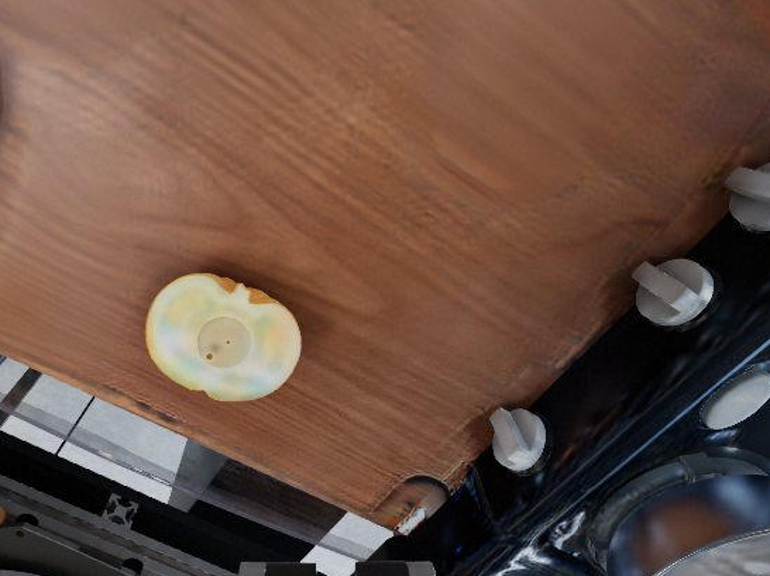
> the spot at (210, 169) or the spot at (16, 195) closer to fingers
the spot at (210, 169)
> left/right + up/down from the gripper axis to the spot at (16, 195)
To center the spot at (16, 195) on the tool axis, the gripper moves 12.6 centimeters left and 3.8 centimeters up.
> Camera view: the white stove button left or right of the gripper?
I'd say right.
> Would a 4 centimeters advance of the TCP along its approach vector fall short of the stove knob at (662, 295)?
yep
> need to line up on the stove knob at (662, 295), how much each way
The offset is 13.2 centimeters right and 0.5 centimeters up.
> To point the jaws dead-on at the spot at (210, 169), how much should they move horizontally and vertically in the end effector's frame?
Aligning the claw with the spot at (210, 169) in gripper coordinates takes 4.5 centimeters left and 4.8 centimeters up.
